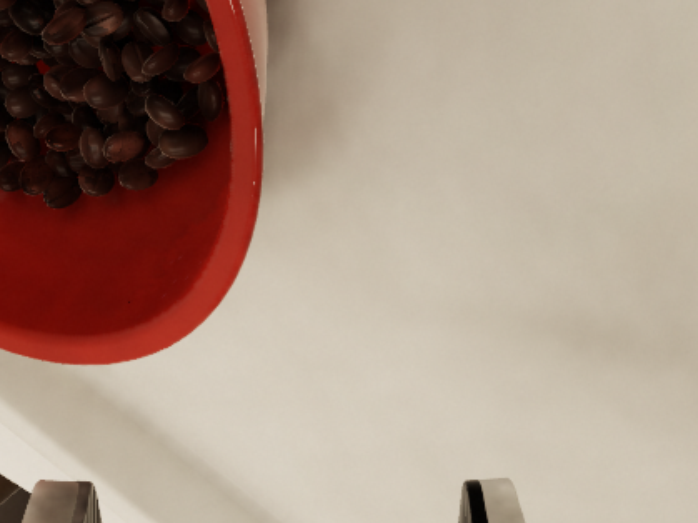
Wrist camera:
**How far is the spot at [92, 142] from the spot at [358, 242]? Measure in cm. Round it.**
~7cm

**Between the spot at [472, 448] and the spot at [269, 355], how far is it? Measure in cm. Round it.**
It's about 6cm.

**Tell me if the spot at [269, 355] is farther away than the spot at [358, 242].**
Yes.

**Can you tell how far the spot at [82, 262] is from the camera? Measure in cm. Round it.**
Roughly 24cm from the viewpoint.

